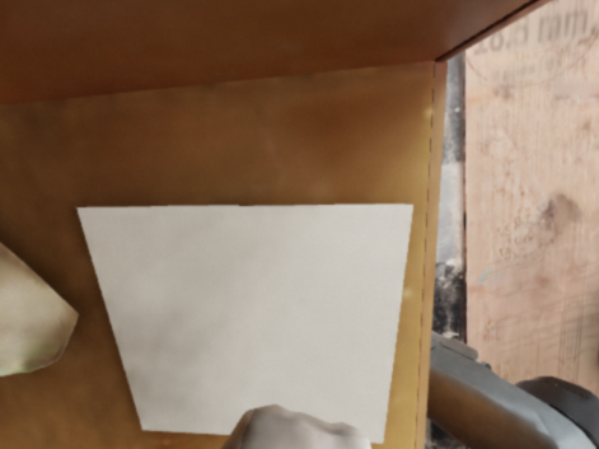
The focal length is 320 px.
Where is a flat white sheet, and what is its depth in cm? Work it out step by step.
Pixel: (265, 275)
Edge pixels: (112, 325), (397, 323)
Apparent size = sqrt((397 - 112)**2 + (325 - 323)**2) = 285 px
True size ~ 13.6 cm
Depth = focal length * true size / apparent size = 320 * 13.6 / 285 = 15.3 cm
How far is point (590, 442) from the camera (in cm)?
31.0
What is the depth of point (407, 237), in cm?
14.2
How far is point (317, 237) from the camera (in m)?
0.142
